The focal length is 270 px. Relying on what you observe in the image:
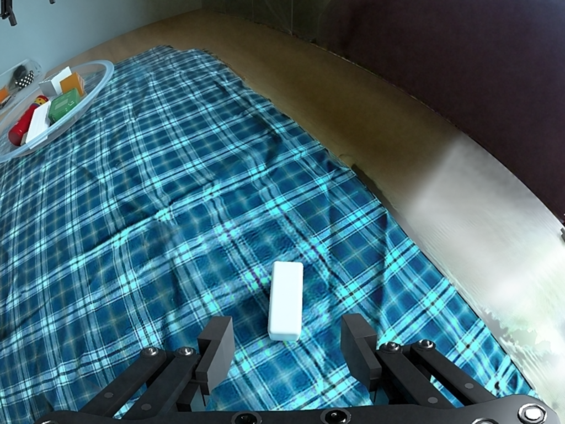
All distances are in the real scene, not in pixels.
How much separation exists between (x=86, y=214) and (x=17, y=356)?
13.2 cm

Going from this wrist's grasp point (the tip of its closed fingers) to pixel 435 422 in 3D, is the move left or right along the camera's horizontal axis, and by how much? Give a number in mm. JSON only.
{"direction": "right", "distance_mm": 23}

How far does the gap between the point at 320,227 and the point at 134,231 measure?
0.432ft

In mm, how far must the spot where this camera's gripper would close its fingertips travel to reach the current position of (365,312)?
73

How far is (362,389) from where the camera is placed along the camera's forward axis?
4.77 inches

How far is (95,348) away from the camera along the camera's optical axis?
128mm

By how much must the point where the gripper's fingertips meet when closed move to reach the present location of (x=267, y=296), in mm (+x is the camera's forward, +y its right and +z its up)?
(60, -11, -3)

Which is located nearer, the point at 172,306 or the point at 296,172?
the point at 172,306

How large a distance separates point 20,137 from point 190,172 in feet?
0.956

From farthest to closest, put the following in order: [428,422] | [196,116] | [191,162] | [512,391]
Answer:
[196,116], [191,162], [512,391], [428,422]

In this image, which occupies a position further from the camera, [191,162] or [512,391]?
[191,162]

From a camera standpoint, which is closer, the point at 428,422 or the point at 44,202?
the point at 428,422

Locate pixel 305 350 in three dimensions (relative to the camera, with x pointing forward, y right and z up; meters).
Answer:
(0.135, 0.012, -0.075)

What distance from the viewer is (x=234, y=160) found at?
21.7 centimetres

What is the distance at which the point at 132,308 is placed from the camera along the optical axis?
0.145 metres

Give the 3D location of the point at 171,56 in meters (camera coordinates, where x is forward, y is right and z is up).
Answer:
(0.359, -0.175, 0.246)

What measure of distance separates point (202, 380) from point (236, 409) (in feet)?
0.276

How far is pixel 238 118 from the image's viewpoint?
250mm

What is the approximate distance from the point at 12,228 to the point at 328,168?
1.018 ft

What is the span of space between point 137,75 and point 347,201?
354 millimetres

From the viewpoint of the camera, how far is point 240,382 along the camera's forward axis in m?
0.124

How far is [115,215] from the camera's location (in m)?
0.185

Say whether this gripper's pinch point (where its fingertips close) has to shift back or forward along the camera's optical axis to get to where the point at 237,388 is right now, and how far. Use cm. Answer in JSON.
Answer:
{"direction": "forward", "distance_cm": 2.9}

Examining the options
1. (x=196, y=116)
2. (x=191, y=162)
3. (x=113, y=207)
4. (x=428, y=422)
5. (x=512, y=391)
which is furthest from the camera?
(x=196, y=116)

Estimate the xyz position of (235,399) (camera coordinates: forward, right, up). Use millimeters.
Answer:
(118, -24, -98)

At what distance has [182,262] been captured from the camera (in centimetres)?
16.4

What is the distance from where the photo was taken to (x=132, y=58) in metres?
0.381
